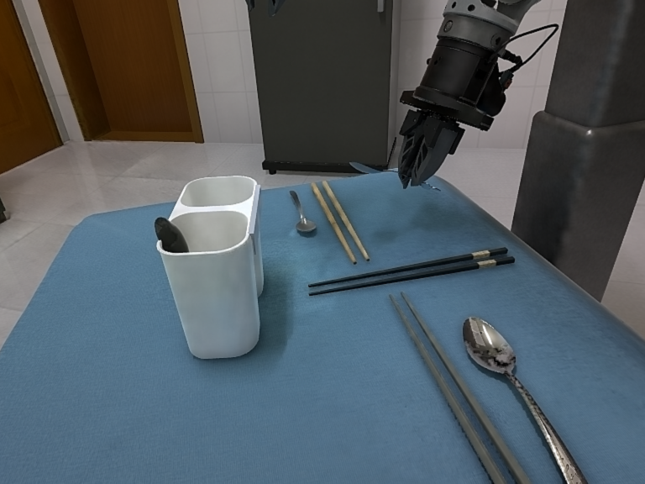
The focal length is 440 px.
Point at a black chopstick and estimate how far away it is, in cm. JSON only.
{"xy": [405, 268], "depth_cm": 51.2}
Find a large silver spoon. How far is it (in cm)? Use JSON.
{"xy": [489, 343], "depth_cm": 40.4}
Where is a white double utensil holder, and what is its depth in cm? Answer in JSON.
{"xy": [225, 313], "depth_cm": 39.0}
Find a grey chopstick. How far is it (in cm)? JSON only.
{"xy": [483, 455], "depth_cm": 31.1}
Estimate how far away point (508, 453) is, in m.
0.311
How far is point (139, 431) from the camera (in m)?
0.362
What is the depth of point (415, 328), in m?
0.435
